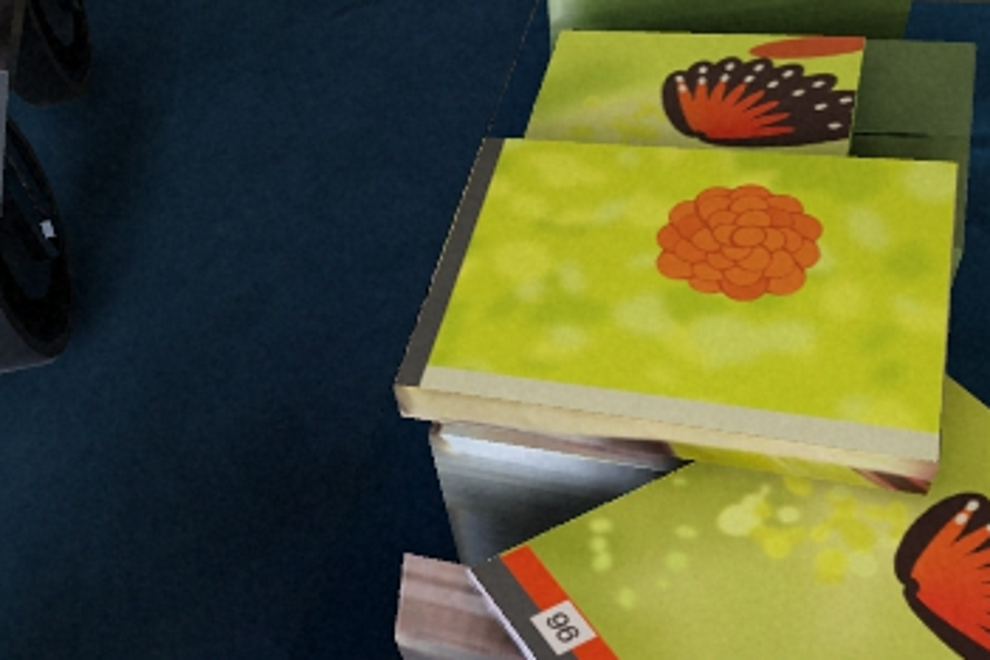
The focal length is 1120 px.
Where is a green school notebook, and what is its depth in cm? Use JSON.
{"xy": [802, 624], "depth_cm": 44.0}
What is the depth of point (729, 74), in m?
0.62
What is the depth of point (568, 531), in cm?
48.4
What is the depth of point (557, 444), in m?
0.53
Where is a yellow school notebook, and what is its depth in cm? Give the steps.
Location: (782, 339)
Opposite edges: (443, 253), (947, 330)
Size in the image = √((947 − 443)² + (330 − 253)²) = 510 px
Actual size ≈ 22.6 cm
Depth = focal length × actual size / size in the image = 1120 × 22.6 / 510 = 49.6 cm
